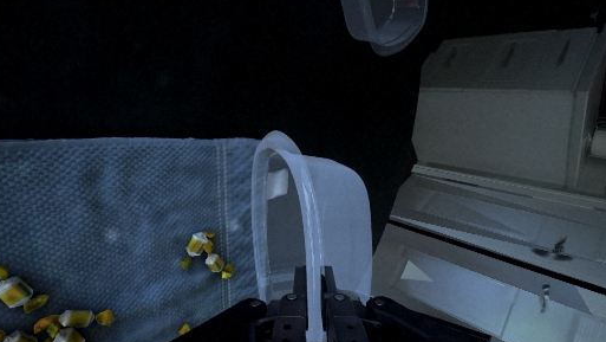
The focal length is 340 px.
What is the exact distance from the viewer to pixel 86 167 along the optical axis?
0.286 metres

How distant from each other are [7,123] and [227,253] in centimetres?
24.3

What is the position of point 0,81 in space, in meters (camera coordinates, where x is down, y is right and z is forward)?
(-0.065, -0.219, 0.247)

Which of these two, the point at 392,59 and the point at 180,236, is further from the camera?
the point at 392,59

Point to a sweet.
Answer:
[14,294]

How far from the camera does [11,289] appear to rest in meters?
0.254

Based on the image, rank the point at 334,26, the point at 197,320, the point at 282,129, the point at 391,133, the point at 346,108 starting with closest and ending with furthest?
the point at 197,320 → the point at 282,129 → the point at 334,26 → the point at 346,108 → the point at 391,133

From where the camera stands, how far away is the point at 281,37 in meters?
0.419

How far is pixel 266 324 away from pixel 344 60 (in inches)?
17.13

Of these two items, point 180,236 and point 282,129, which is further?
point 282,129

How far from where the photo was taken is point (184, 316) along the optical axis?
0.377 meters

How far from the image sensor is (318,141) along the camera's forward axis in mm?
499

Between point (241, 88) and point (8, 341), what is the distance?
307 mm

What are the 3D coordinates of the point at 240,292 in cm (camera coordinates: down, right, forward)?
(15.8, -8.1, 43.2)

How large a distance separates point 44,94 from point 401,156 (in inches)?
22.82

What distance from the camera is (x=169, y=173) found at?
339 mm

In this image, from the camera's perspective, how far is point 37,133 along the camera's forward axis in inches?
10.50

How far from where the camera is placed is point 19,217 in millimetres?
261
